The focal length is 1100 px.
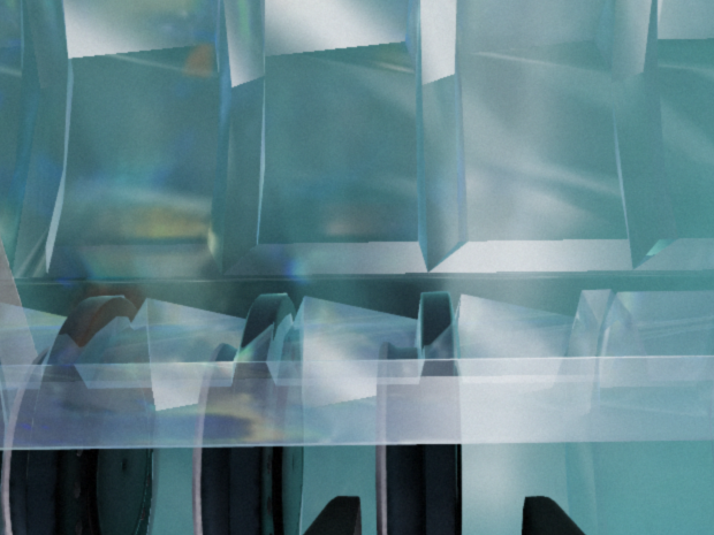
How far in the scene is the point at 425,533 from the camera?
11.1 centimetres

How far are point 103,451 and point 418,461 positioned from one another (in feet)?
0.12

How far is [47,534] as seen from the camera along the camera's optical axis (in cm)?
11.3

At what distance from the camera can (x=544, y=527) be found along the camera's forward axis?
0.355 feet

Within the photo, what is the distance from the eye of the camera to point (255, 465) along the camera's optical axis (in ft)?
0.37

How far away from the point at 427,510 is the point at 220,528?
24 mm

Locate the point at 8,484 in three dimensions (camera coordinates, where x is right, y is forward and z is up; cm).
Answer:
(-3.7, 11.9, -2.3)

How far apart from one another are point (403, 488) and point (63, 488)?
35mm

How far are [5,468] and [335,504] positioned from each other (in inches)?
1.39

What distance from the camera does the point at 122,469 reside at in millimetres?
132

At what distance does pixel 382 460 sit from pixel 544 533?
20mm

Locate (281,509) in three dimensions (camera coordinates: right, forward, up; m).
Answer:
(-0.008, 0.121, -0.027)

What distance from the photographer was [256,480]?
0.366 ft

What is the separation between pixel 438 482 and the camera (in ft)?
0.36

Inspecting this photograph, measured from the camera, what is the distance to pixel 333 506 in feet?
0.38

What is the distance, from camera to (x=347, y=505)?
0.12 meters

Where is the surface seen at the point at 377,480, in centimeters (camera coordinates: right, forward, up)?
(0.2, 11.7, -2.3)
